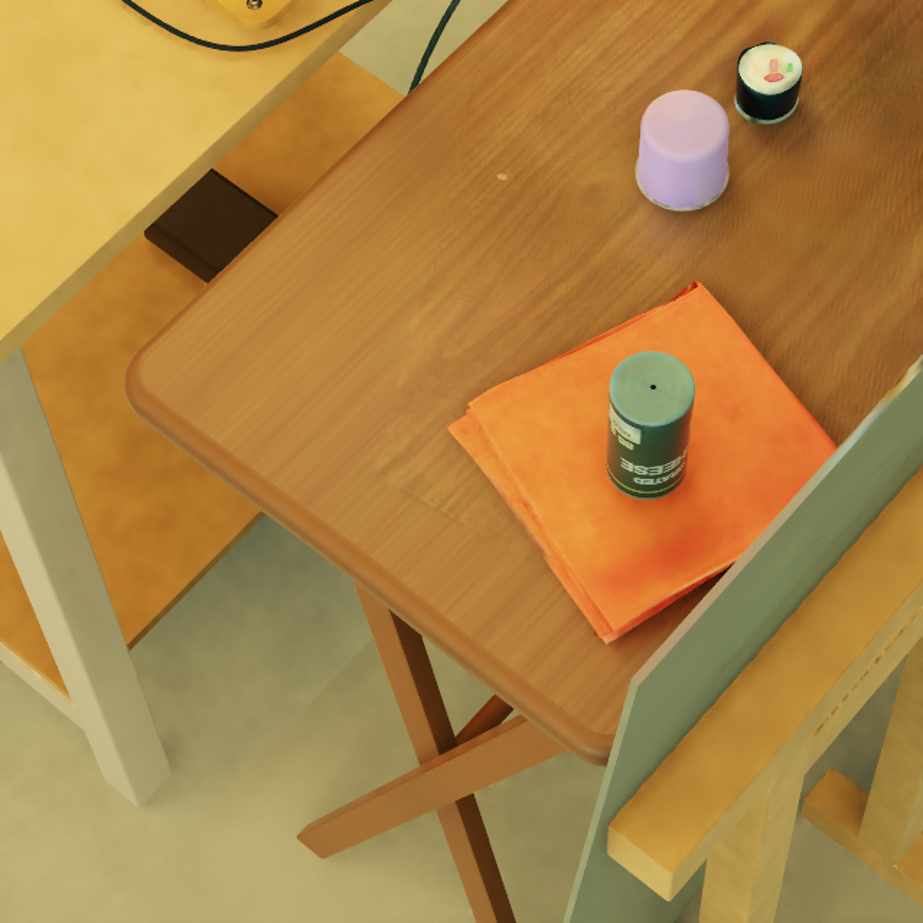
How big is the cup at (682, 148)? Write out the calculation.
Physical size ≈ 6.3 cm
Endpoints: (682, 89), (682, 210)
Size in pixels = 210 - 89 = 121 px
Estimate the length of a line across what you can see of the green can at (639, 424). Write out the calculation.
Physical size ≈ 3.9 cm
Endpoints: (607, 423), (690, 427)
Size in pixels = sqrt((690 - 607)^2 + (427 - 423)^2) = 83 px
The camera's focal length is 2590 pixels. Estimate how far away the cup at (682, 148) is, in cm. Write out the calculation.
Distance = focal length * physical size / size in pixels = 2590 * 6.3 / 121 = 134.9 cm
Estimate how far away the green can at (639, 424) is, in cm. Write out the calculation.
Distance = focal length * physical size / size in pixels = 2590 * 3.9 / 83 = 121.7 cm
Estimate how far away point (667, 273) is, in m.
1.340
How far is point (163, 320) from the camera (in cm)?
200.0
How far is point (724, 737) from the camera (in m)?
1.268
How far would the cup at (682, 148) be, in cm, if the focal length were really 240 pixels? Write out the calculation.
Distance = focal length * physical size / size in pixels = 240 * 6.3 / 121 = 12.5 cm
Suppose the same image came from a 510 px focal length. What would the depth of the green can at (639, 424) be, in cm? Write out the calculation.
Distance = focal length * physical size / size in pixels = 510 * 3.9 / 83 = 24.0 cm
